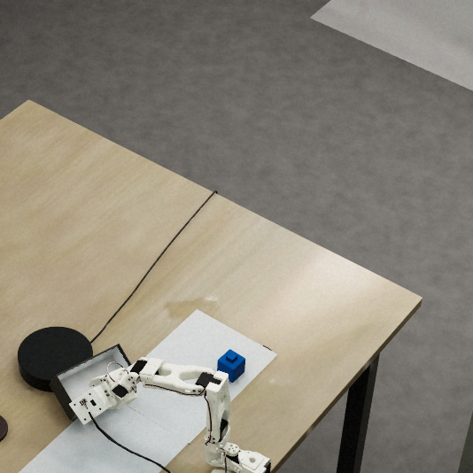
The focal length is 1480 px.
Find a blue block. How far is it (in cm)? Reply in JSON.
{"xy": [232, 366], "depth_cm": 299.1}
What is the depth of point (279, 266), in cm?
326.8
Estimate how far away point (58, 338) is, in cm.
300.8
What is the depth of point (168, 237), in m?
3.297
